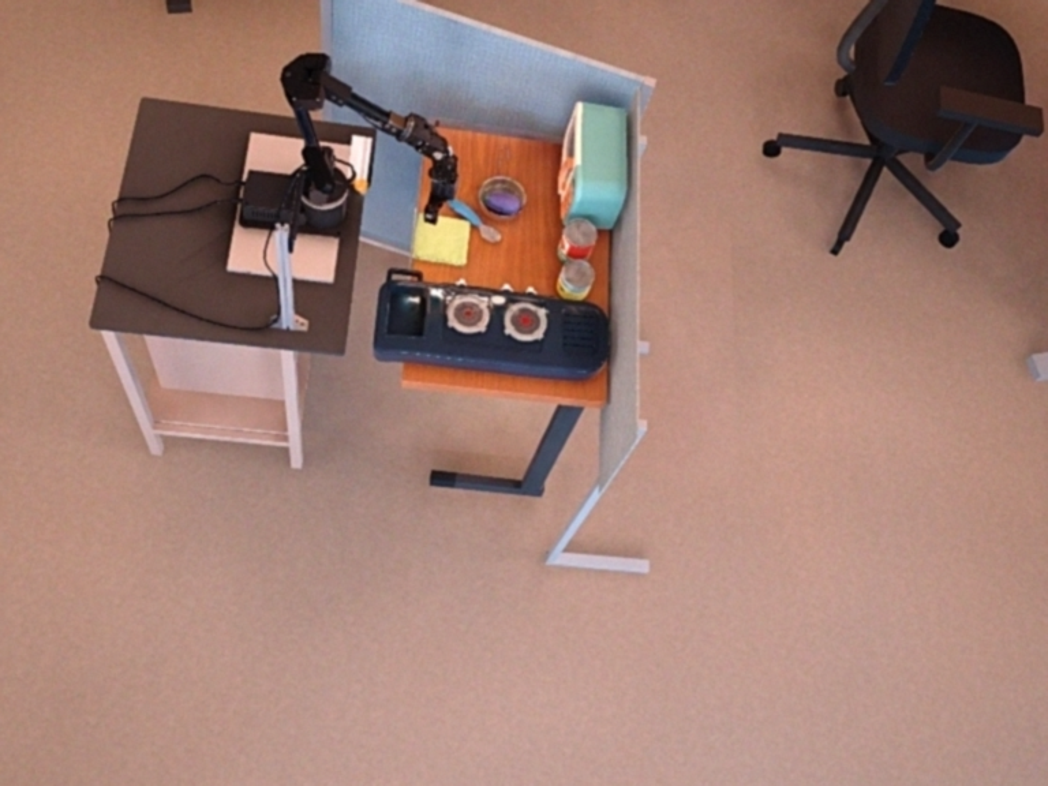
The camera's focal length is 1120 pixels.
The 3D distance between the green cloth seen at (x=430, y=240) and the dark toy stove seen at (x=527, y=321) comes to 27 cm.
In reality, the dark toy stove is 17 cm wide.
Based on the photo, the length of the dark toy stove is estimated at 45 cm.
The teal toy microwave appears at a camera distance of 218 cm.
